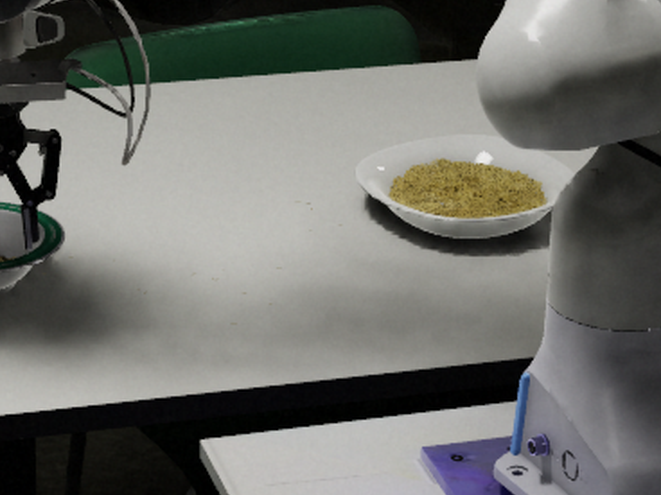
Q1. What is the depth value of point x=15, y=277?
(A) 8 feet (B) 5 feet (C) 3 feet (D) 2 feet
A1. A

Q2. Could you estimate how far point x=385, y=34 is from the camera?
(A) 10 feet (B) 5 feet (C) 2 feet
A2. A

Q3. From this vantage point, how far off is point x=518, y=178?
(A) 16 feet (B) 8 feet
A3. B

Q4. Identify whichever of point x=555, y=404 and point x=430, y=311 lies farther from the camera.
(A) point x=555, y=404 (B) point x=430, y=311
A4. B

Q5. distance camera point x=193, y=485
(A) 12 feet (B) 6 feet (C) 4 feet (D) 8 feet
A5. D

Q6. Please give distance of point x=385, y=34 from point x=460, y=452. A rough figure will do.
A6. 4 feet

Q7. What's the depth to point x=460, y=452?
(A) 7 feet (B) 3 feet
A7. A

